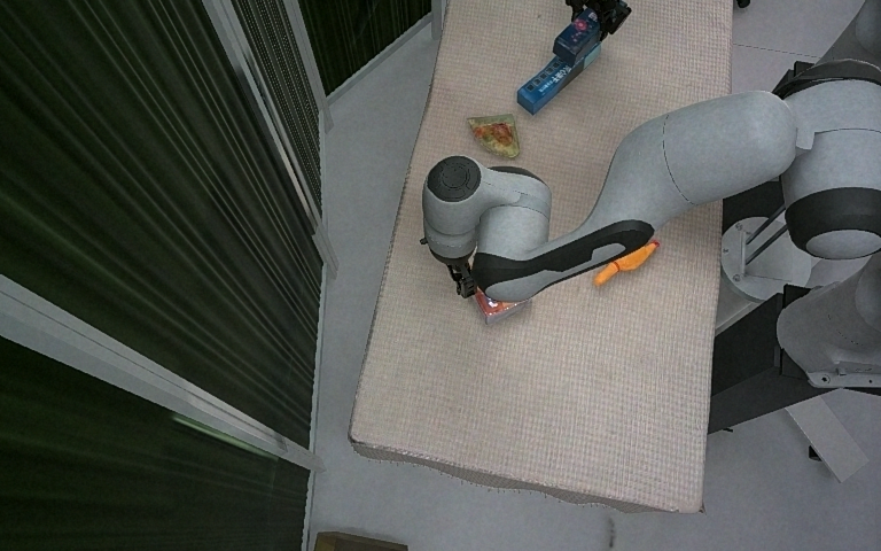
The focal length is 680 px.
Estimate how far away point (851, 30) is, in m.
1.196
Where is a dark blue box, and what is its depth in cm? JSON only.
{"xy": [575, 49], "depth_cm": 129.3}
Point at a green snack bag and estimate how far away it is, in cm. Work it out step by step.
Pixel: (488, 130)
Edges: (476, 138), (517, 134)
Span in pixels = √((517 − 476)² + (138 − 134)²) = 41 px
Physical span ≈ 8.1 cm
Depth = focal length × physical span ÷ span in pixels = 680 × 8.1 ÷ 41 = 134.3 cm
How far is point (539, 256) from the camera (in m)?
0.846
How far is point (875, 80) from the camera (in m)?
0.701
